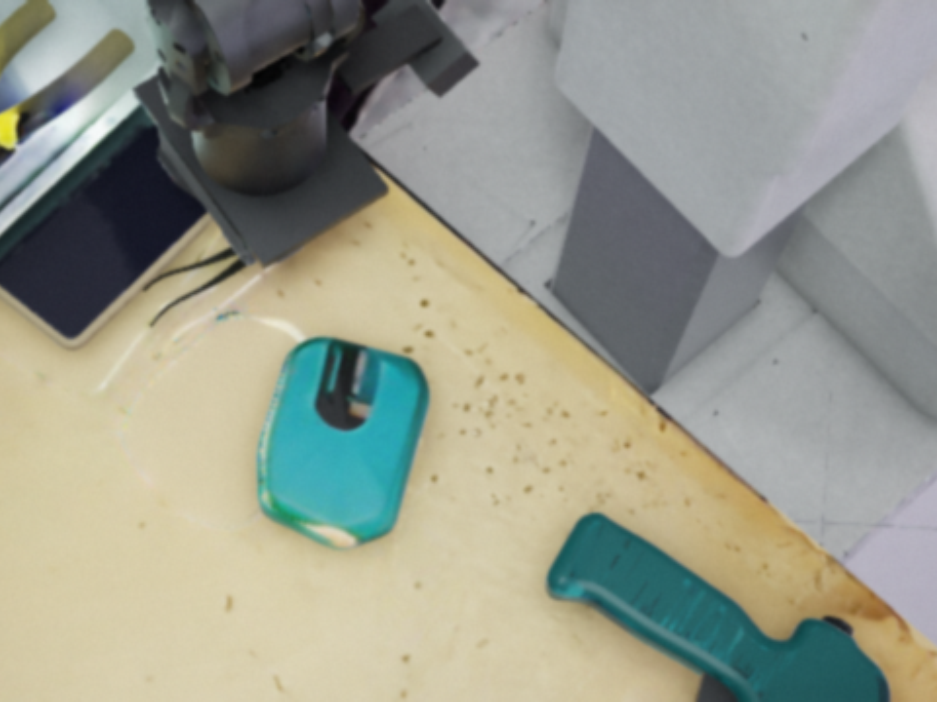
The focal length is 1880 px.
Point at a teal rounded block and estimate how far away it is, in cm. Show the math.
Location: (348, 480)
Endpoints: (311, 540), (365, 345)
Span in the image = sqrt((365 - 311)^2 + (540 - 345)^2) = 202 px
True span ≈ 9.5 cm
Distance from the camera = focal length * true span / span in the image = 1880 * 9.5 / 202 = 88.4 cm
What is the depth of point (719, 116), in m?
1.03
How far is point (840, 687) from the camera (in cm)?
83.4
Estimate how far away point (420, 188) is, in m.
1.48
